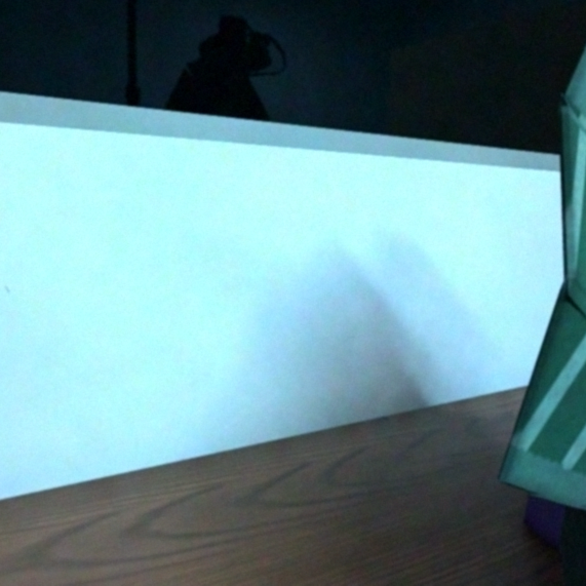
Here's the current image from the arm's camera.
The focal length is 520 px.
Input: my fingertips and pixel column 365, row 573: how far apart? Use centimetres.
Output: about 43.0 cm
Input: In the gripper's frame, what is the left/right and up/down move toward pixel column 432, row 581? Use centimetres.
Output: 11.7 cm right, then 24.9 cm down
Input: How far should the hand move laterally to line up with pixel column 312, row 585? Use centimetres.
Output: 1.5 cm right
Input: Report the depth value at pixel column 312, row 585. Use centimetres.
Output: about 42.9 cm
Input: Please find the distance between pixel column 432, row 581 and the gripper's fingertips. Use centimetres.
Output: about 44.0 cm
